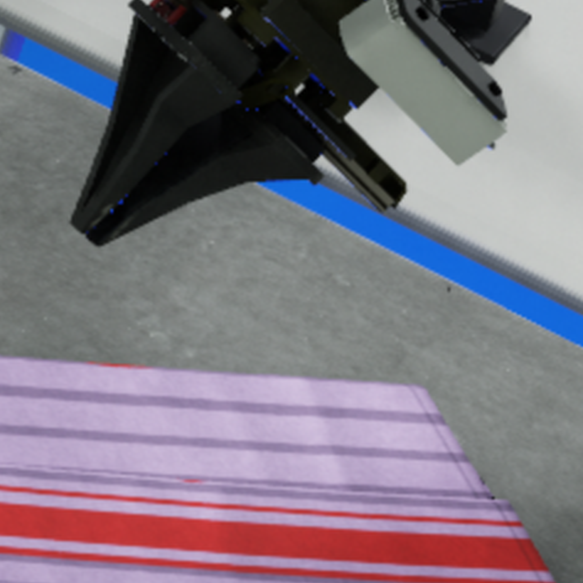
3D distance between the surface at (239, 38) and the surface at (382, 439) (m) = 0.30
the surface at (458, 507) camera depth (m) = 1.92
lens-to-surface at (239, 38) distance (m) = 1.70
the surface at (416, 79) observed depth (m) = 1.65
depth to the surface at (151, 202) (m) = 1.72
the surface at (382, 439) observed depth (m) = 1.95
